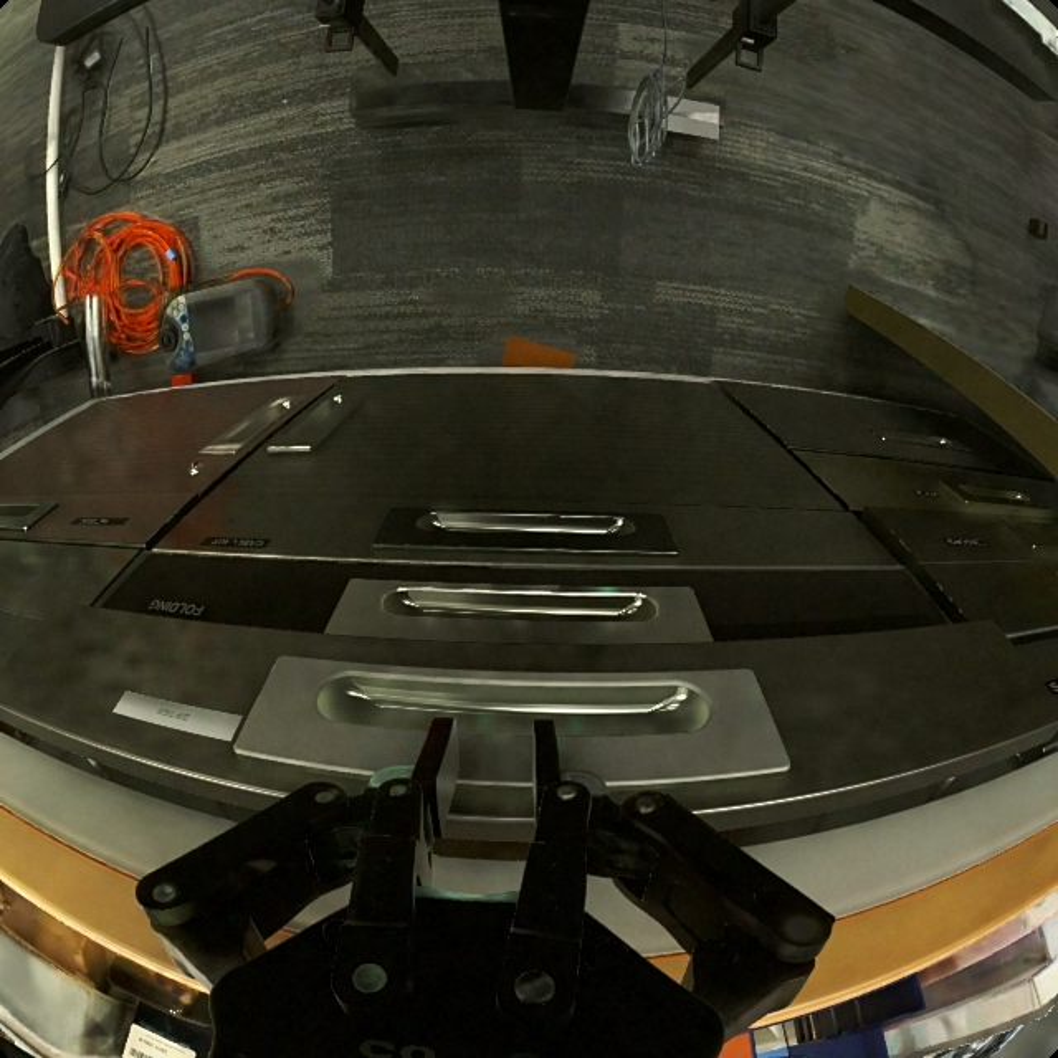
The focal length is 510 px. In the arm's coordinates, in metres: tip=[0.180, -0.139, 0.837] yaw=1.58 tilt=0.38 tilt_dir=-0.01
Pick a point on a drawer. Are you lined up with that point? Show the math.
Drawer: pixel (305, 518)
Going straight down, the gripper lands at: (527, 327)
Offset right in the picture ≈ -0.158 m
Offset up in the picture ≈ -0.038 m
Picture right, in the arm's axes = (cos(yaw), sin(yaw)) = (cos(1.58), sin(1.58)) = (-0.009, 1.000)
Picture up, in the arm's axes = (-sin(yaw), cos(yaw)) = (-1.000, -0.009)
Move = offset right * picture right + offset up * picture up = -0.158 * (-0.009, 1.000) + (-0.038) * (-1.000, -0.009) = (0.039, -0.158) m
Goal = tip + move = (0.180, -0.139) + (0.039, -0.158) = (0.219, -0.297) m
Length of the move = sqrt(0.039^2 + (-0.158)^2) = 0.163 m
Lined up (within 0.02 m)? 0.163 >= 0.02, so no
